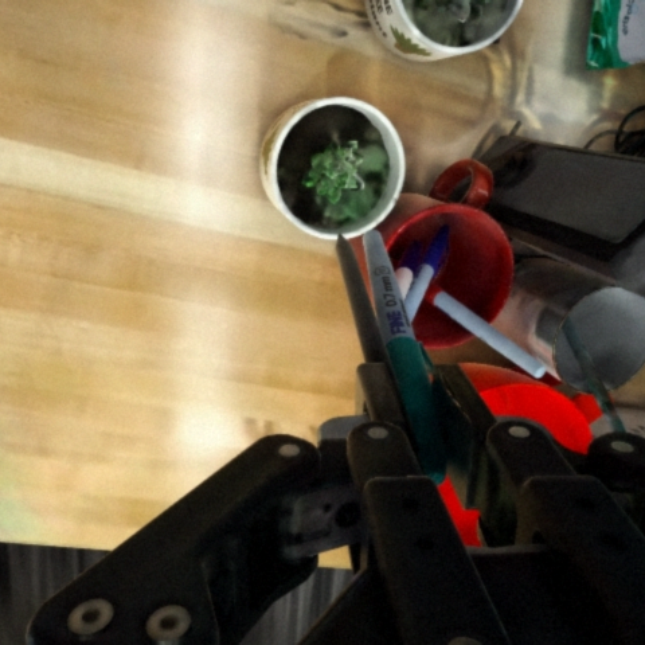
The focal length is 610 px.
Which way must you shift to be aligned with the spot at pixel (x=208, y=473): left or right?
Left
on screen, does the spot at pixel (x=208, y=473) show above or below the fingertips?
Below
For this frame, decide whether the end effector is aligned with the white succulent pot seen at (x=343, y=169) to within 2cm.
No
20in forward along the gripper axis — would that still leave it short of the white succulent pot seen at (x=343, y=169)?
No
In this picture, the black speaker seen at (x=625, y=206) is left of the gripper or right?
Right
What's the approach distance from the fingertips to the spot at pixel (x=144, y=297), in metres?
0.243m
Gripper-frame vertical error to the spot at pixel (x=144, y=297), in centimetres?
Down 4.2cm
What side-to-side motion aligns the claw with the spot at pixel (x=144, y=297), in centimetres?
Left 12.8cm
